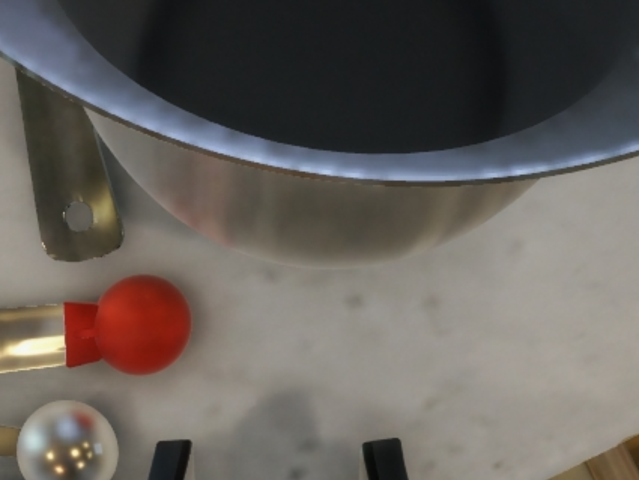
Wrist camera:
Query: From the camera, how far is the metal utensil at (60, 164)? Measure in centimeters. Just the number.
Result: 20.9
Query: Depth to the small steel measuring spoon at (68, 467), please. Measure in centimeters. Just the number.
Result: 19.9
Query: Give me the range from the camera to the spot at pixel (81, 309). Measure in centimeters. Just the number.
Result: 20.6
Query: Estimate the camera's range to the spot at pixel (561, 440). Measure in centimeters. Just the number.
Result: 21.3
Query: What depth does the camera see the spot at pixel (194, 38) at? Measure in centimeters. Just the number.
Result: 21.4
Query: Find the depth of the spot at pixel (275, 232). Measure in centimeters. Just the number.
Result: 12.7
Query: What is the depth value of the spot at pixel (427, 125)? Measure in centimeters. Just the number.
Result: 21.5
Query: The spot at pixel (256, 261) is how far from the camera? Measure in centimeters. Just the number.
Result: 21.3
